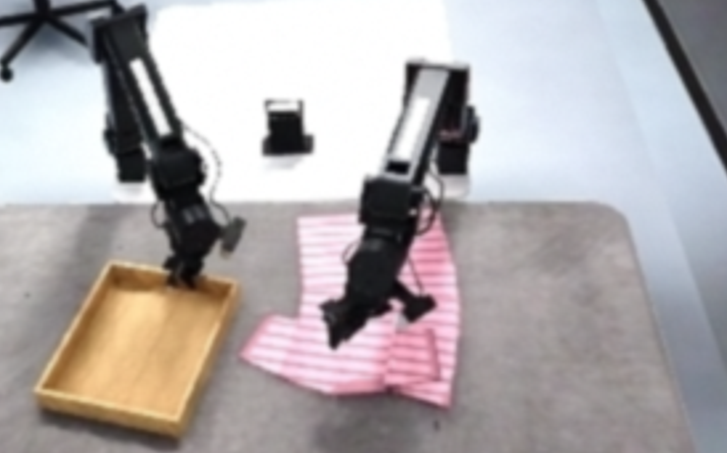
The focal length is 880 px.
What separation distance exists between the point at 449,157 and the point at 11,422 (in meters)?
0.886

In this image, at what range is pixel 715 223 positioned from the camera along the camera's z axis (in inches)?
106.93

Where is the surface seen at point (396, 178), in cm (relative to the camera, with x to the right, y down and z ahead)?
(3.7, -5.7, 111.2)

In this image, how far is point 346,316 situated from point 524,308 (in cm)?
36.9

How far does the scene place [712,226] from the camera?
2707 mm

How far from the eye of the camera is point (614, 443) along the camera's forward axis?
1.233 metres

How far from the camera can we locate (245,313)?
140.3cm

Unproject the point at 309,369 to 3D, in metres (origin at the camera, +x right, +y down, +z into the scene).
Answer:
(-0.083, 0.216, 1.312)

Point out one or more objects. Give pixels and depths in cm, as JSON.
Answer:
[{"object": "box", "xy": [149, 364], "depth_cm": 131.3}]

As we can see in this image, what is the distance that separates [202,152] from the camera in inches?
67.74

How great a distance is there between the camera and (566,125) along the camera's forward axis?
3084 mm

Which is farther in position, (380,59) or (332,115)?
(380,59)

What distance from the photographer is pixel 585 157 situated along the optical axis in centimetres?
295.4

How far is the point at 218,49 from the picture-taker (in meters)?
1.998

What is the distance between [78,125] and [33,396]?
6.640ft

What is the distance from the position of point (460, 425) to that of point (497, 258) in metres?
0.352

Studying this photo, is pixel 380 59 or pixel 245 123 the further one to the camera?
pixel 380 59
